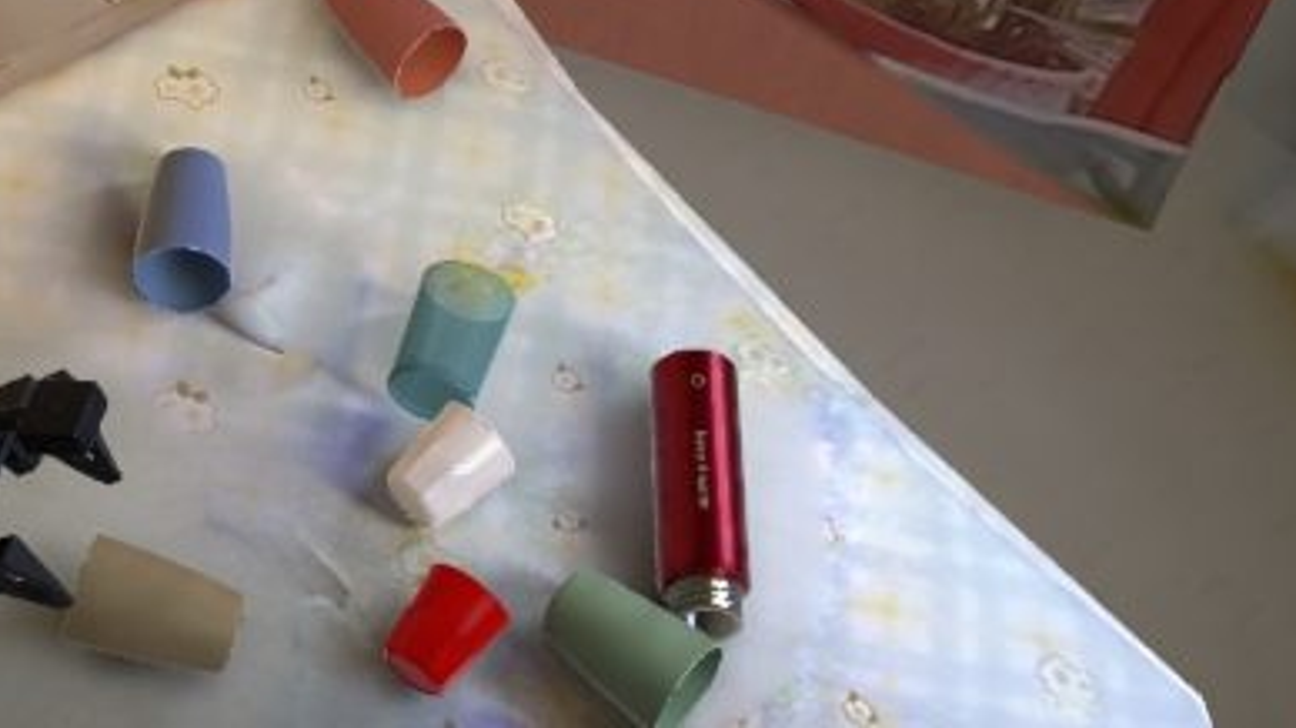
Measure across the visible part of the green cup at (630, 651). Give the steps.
Physical size ≈ 12.0 cm
Edge pixels: (551, 598), (701, 698)
Size in pixels = sqrt((701 - 551)^2 + (698 - 598)^2) = 180 px
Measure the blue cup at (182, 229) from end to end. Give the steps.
Physical size ≈ 12.0 cm
Edge pixels: (182, 146), (182, 313)
Size in pixels = 313 - 146 = 167 px
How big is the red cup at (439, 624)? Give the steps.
Physical size ≈ 7.9 cm
Edge pixels: (394, 670), (480, 584)
Size in pixels = sqrt((480 - 394)^2 + (670 - 584)^2) = 122 px
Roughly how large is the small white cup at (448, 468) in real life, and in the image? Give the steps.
Physical size ≈ 8.4 cm
Edge pixels: (404, 513), (490, 427)
Size in pixels = sqrt((490 - 404)^2 + (513 - 427)^2) = 122 px
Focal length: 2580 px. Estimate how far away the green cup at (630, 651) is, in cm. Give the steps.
Distance from the camera = focal length * physical size / size in pixels = 2580 * 12.0 / 180 = 172.0 cm
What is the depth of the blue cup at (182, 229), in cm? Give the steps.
Distance from the camera = focal length * physical size / size in pixels = 2580 * 12.0 / 167 = 185.4 cm
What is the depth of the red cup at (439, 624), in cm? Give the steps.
Distance from the camera = focal length * physical size / size in pixels = 2580 * 7.9 / 122 = 167.1 cm
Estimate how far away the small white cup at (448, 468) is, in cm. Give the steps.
Distance from the camera = focal length * physical size / size in pixels = 2580 * 8.4 / 122 = 177.6 cm
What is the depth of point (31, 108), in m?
1.924
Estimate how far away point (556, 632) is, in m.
1.661
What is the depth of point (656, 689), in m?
1.616
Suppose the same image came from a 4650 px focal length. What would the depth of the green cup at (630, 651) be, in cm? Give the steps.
Distance from the camera = focal length * physical size / size in pixels = 4650 * 12.0 / 180 = 310.0 cm
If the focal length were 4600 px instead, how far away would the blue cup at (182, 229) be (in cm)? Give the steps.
Distance from the camera = focal length * physical size / size in pixels = 4600 * 12.0 / 167 = 330.5 cm
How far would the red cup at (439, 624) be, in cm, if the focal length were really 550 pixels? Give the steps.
Distance from the camera = focal length * physical size / size in pixels = 550 * 7.9 / 122 = 35.6 cm
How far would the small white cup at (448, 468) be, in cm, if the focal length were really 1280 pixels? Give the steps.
Distance from the camera = focal length * physical size / size in pixels = 1280 * 8.4 / 122 = 88.1 cm
